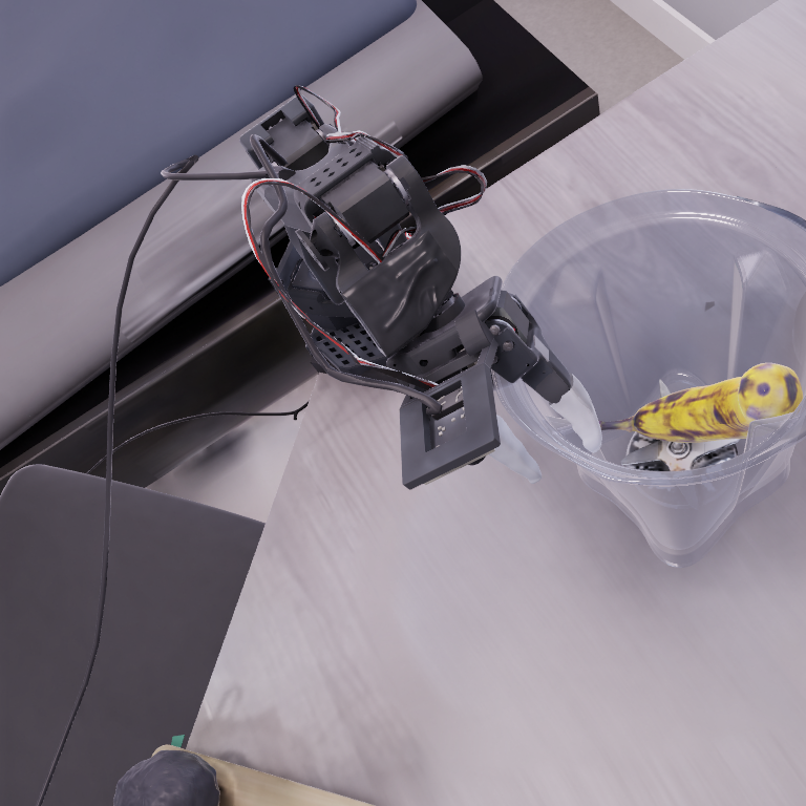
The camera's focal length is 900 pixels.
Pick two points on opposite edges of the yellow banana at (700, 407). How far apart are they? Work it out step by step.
Real span ≈ 3.6 cm
Endpoints: (694, 387), (712, 440)
Span in the image = √((712 − 694)² + (440 − 387)²) = 56 px
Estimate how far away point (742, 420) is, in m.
0.514
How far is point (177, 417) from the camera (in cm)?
160.8
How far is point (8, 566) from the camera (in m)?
1.070
